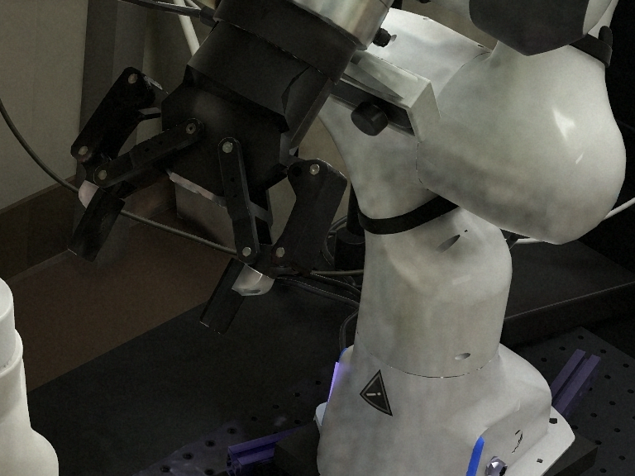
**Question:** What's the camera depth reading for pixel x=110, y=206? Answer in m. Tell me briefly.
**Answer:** In this image, the depth of pixel x=110, y=206 is roughly 1.41 m.

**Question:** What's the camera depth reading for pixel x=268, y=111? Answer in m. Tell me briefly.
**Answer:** In this image, the depth of pixel x=268, y=111 is roughly 1.36 m.

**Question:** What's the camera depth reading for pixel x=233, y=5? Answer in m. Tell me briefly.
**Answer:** In this image, the depth of pixel x=233, y=5 is roughly 1.37 m.

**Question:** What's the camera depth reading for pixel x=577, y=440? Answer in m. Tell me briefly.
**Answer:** In this image, the depth of pixel x=577, y=440 is roughly 2.12 m.

